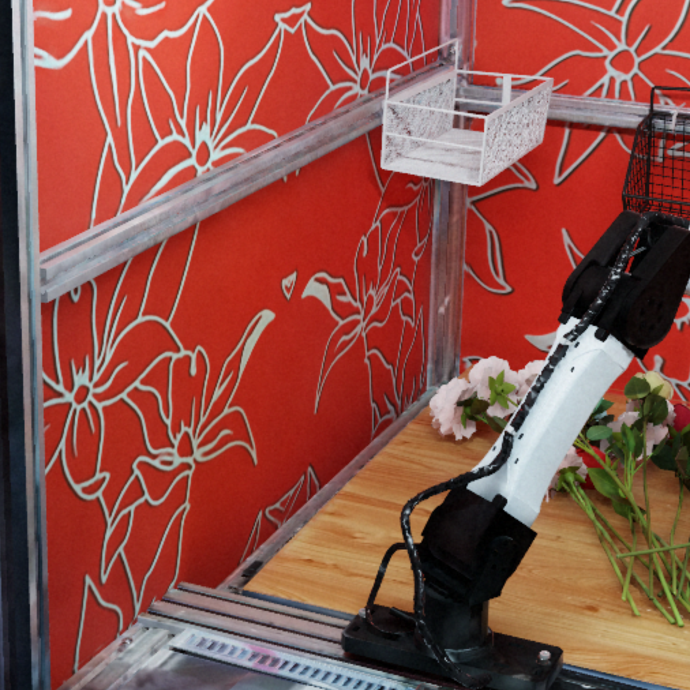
<question>Tell me the distance between the white mesh basket located at (490, 157) and point (207, 461). Roughly is fine.</question>
<answer>51 cm.</answer>
<question>How much is the distance from point (2, 261) to point (532, 378)? Roughly is fine.</question>
<answer>92 cm.</answer>
<question>is point (532, 378) closer than 100 cm to the camera
True or false?</question>
<answer>False.</answer>
<question>I want to know how far the white mesh basket located at (490, 157) is from the camera. Roughly is fine.</question>
<answer>208 cm.</answer>
